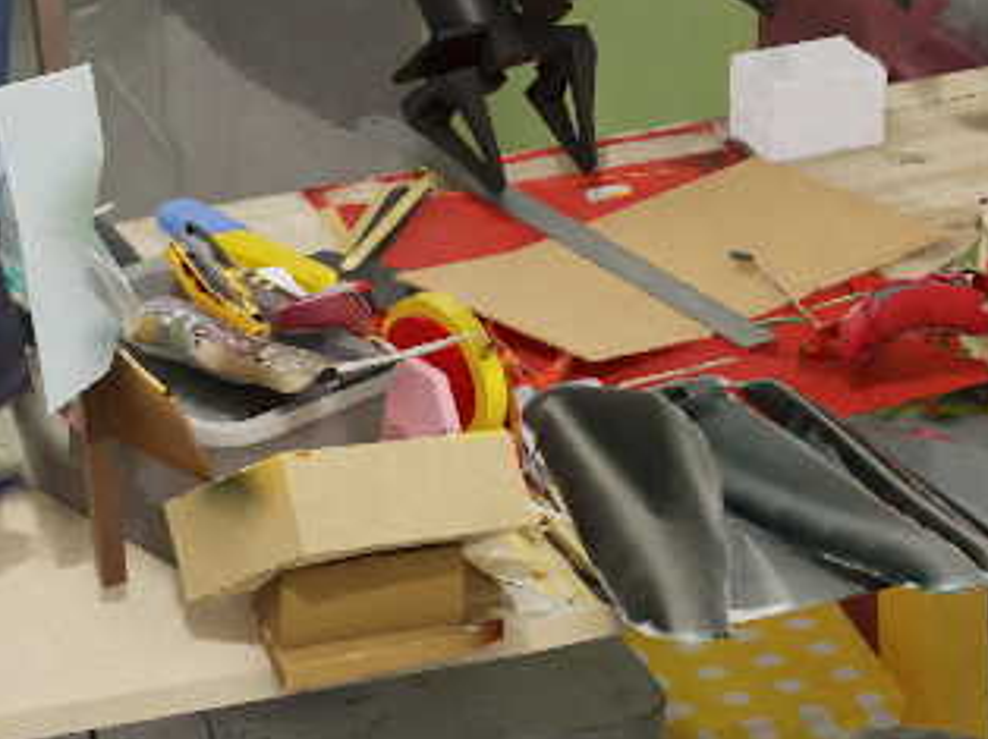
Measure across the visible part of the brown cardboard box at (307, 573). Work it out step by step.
Real span ≈ 13.4 cm
Edge pixels: (282, 688), (337, 446)
Apparent span = √((337 − 282)² + (688 − 446)²) = 248 px
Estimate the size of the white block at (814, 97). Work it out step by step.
Real span ≈ 10.2 cm
Edge pixels: (730, 112), (886, 86)
Apparent span = √((886 − 730)² + (112 − 86)²) = 158 px
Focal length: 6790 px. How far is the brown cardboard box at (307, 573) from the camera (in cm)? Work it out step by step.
Depth = focal length × real span / apparent span = 6790 × 13.4 / 248 = 366.9 cm
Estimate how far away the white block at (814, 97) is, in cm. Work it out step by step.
Depth = focal length × real span / apparent span = 6790 × 10.2 / 158 = 438.3 cm
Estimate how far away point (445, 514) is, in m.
3.65
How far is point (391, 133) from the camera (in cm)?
434.0
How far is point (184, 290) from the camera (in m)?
3.91
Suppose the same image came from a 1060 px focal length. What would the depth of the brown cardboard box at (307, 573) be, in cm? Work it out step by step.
Depth = focal length × real span / apparent span = 1060 × 13.4 / 248 = 57.3 cm
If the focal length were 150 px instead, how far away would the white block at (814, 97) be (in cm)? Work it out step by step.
Depth = focal length × real span / apparent span = 150 × 10.2 / 158 = 9.7 cm
